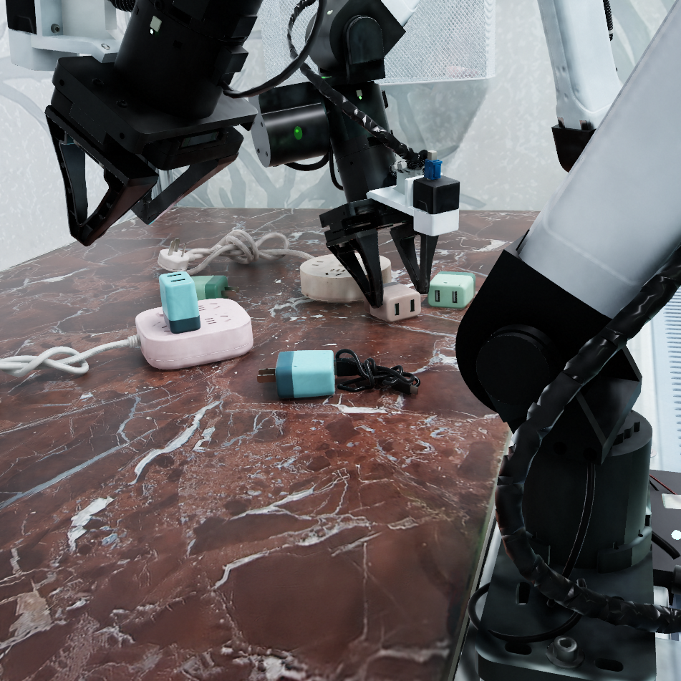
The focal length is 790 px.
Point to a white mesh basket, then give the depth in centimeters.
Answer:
(490, 67), 114.2 centimeters

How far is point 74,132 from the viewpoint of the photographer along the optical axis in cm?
41.8

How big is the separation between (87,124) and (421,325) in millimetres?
420

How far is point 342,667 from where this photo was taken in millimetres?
353

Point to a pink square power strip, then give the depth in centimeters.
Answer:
(233, 328), 69.6 centimeters

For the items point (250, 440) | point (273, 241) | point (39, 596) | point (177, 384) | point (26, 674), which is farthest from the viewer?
point (273, 241)

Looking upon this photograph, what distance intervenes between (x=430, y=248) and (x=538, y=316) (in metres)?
0.445

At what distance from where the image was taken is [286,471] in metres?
0.517

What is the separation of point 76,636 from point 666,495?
32.2 cm

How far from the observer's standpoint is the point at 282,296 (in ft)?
2.866

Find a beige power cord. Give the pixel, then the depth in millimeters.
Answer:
(230, 250), 982 millimeters

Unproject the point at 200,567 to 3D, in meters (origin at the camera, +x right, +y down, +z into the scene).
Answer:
(-0.076, 0.123, 0.427)

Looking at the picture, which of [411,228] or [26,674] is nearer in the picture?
[26,674]

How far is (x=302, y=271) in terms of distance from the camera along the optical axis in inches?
33.53

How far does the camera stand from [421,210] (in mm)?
689

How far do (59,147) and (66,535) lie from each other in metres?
0.223

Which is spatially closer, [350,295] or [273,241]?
[350,295]

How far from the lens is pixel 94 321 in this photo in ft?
2.727

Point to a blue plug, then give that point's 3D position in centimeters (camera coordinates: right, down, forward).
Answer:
(178, 320), at (-13.9, -1.7, 68.1)

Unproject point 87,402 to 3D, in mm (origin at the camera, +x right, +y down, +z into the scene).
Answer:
(-204, 50, 639)

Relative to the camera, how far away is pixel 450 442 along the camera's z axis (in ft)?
1.773
